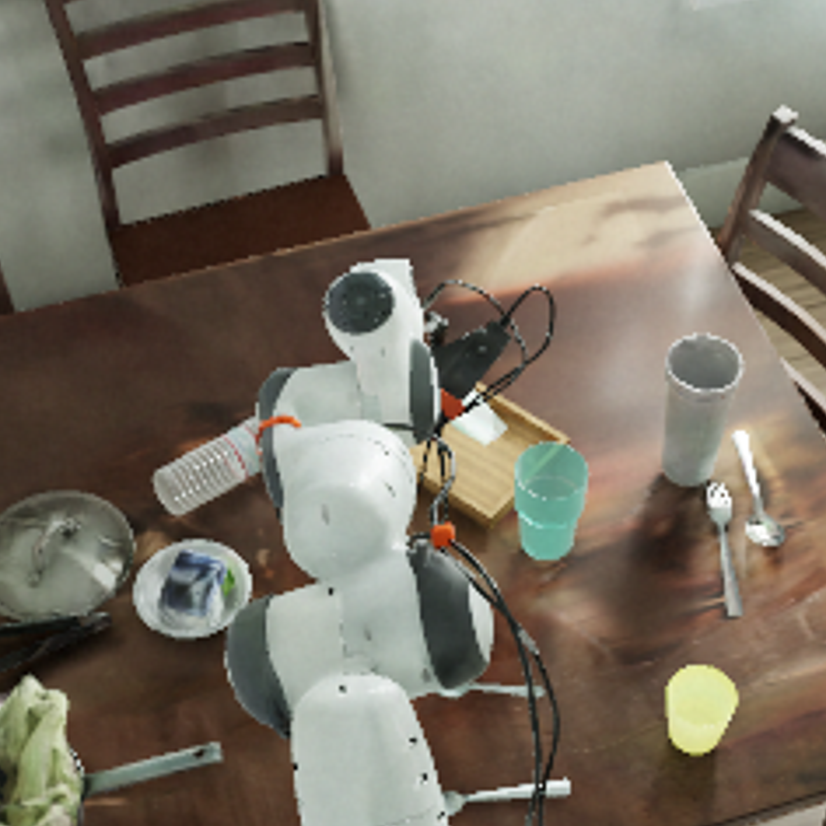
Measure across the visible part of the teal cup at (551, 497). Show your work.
True span ≈ 14.7 cm
Endpoints: (551, 441), (551, 560)
Span in the image = 560 - 441 = 119 px
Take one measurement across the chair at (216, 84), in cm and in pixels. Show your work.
True span ≈ 40.3 cm
Endpoints: (80, 113), (332, 60)
Span in the image = √((332 - 80)² + (113 - 60)²) = 258 px
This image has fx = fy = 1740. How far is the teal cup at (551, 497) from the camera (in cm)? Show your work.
Depth = focal length · true span / span in the image = 1740 · 14.7 / 119 = 214.9 cm
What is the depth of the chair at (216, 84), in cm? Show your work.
Depth = focal length · true span / span in the image = 1740 · 40.3 / 258 = 271.8 cm
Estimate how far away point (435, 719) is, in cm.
198.7
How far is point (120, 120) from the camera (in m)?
2.90
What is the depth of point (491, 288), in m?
2.40
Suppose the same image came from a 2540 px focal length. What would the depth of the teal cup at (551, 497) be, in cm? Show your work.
Depth = focal length · true span / span in the image = 2540 · 14.7 / 119 = 313.8 cm
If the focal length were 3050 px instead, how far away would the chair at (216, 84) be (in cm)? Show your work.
Depth = focal length · true span / span in the image = 3050 · 40.3 / 258 = 476.4 cm
